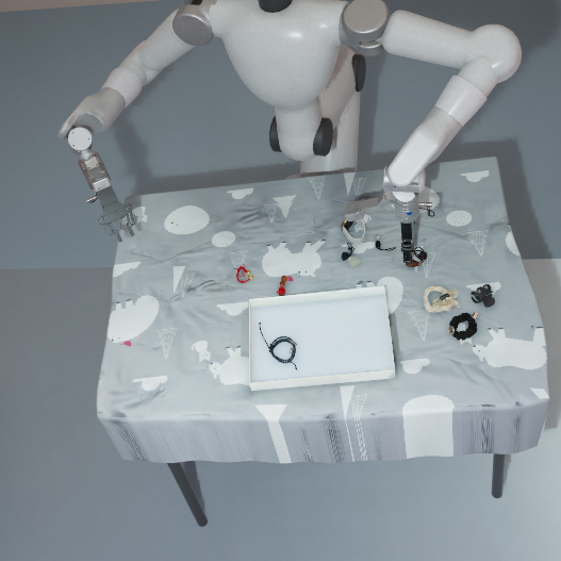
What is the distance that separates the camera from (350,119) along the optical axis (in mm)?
2815

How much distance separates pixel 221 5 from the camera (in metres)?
2.283

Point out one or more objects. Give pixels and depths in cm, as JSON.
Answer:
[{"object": "cream tray box", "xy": [330, 350], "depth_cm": 228.1}]

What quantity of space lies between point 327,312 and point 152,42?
831 millimetres

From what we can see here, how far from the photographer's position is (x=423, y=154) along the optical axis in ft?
6.861

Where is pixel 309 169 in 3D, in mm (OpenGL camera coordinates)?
(86, 330, -2861)

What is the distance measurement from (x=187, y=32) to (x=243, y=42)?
16.8 cm

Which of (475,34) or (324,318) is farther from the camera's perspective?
(324,318)

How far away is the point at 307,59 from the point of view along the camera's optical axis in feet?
7.363

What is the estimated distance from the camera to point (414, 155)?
6.874 ft

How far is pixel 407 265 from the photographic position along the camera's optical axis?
2.392 m

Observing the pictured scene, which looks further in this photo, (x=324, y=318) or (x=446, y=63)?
(x=324, y=318)

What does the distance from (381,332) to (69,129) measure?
2.990 feet

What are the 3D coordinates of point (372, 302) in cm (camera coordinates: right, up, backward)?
(22.2, -5.4, -234.6)

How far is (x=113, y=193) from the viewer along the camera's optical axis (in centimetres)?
238.5

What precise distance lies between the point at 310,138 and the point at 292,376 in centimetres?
66.0

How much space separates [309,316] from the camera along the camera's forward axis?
2347 mm

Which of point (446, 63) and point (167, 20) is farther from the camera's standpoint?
point (167, 20)
